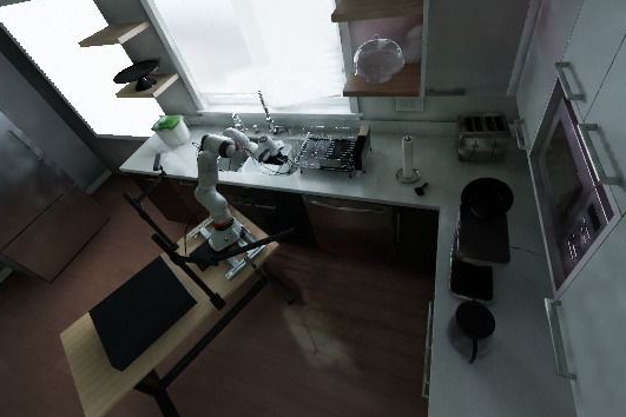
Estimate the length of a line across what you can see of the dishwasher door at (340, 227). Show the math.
True size ~ 59.4 cm
Edges: (311, 224), (393, 234)
Size in pixels = sqrt((393 - 311)**2 + (234 - 224)**2) = 83 px
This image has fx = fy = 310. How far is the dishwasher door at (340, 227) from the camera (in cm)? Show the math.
Depth = focal length * true size / size in pixels = 310 * 59.4 / 83 = 221.9 cm
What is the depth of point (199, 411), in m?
2.04
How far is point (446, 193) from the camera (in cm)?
176.3
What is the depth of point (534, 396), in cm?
107.8
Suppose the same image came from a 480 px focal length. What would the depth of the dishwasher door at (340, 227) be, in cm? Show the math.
Depth = focal length * true size / size in pixels = 480 * 59.4 / 83 = 343.5 cm
